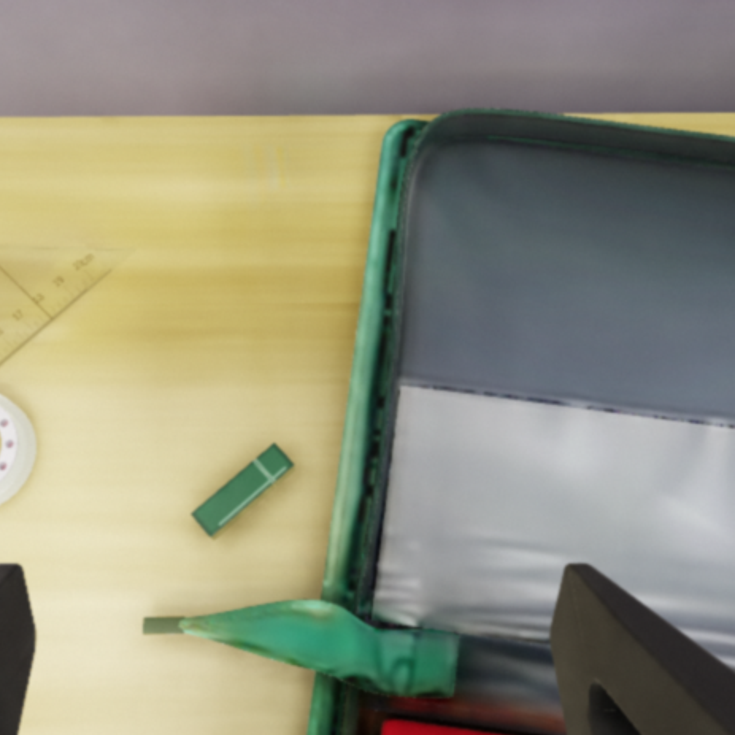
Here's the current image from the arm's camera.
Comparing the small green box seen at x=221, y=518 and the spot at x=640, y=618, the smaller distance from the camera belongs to the spot at x=640, y=618.
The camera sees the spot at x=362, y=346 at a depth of 29 cm.
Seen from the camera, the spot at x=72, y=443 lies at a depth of 30 cm.
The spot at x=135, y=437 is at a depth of 30 cm.
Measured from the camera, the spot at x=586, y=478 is 28 cm away.
